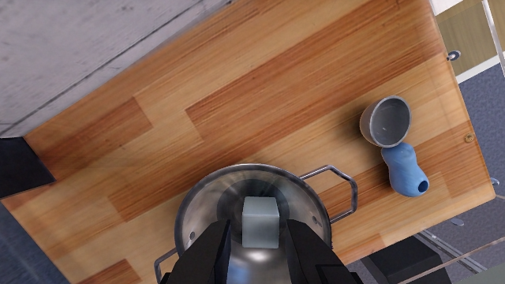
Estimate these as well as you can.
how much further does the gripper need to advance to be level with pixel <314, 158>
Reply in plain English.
Approx. 1.5 in.
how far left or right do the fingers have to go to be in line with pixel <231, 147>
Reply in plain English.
Close to 0.8 in to the left.
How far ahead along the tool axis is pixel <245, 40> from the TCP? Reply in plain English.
Roughly 1.6 in.
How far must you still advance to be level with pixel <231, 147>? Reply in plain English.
1.6 in or so.
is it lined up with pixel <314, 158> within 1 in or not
nope
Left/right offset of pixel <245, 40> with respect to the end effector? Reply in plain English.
0.4 in to the left, roughly.
